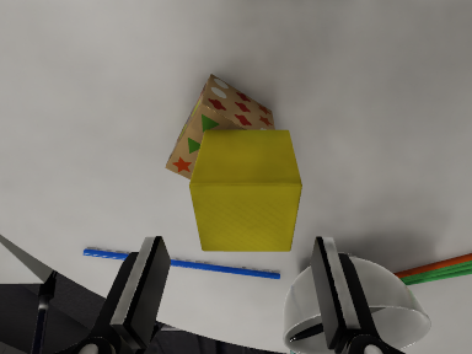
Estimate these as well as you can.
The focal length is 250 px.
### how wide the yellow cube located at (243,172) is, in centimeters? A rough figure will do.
About 5 cm across.

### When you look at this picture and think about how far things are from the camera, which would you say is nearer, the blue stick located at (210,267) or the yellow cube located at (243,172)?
The nearer one is the yellow cube.

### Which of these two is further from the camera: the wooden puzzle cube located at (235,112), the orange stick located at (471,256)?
The orange stick, I'd say.

